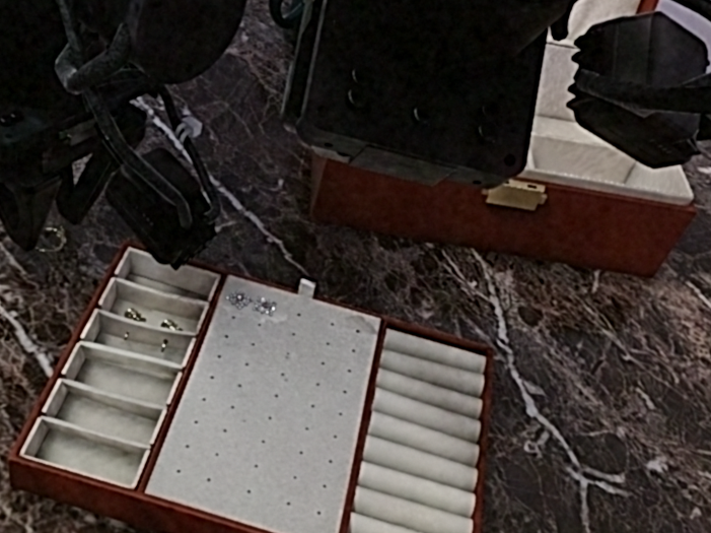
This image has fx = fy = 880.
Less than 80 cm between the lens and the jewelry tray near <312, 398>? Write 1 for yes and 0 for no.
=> 1
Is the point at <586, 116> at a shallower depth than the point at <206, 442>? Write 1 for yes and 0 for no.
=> 1
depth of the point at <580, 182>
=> 56.3 cm.
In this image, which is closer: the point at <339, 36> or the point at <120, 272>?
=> The point at <339, 36>.
